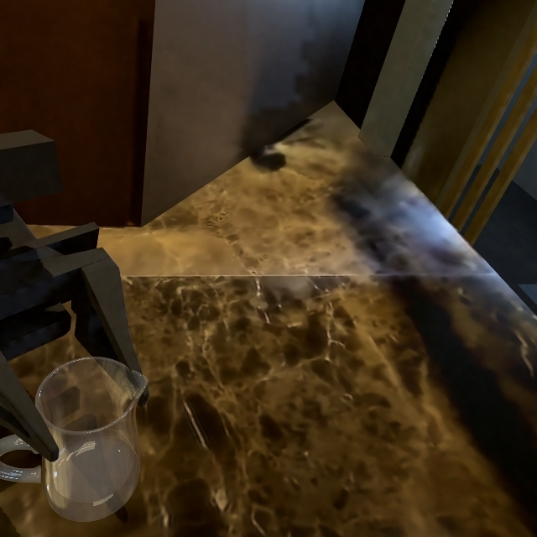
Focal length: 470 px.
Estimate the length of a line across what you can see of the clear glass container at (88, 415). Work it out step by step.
Actual span: about 9.5 cm
Opposite edges: (79, 521), (94, 356)
Apparent span = sqrt((94 - 79)^2 + (521 - 356)^2) = 166 px
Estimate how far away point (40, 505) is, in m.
0.306
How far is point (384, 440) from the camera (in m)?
0.412
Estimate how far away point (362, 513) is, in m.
0.356
